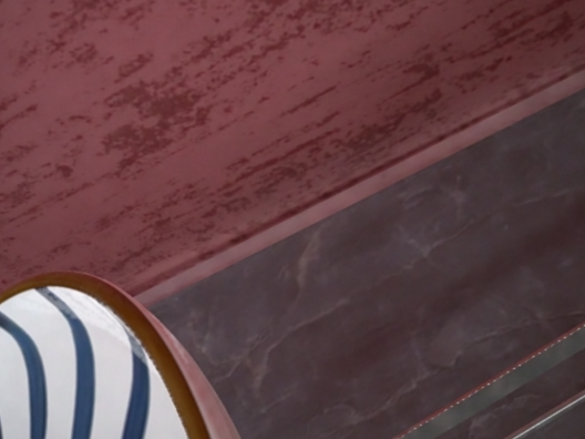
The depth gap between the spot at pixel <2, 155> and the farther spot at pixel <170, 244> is 9.1 cm.
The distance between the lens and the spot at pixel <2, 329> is 18.3 cm.
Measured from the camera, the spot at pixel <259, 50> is 46.8 cm away.
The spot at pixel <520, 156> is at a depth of 48.7 cm.
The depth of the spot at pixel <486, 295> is 45.2 cm.
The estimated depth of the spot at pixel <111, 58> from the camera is 45.6 cm.
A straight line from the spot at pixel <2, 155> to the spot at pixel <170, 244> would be 13.5 cm long.
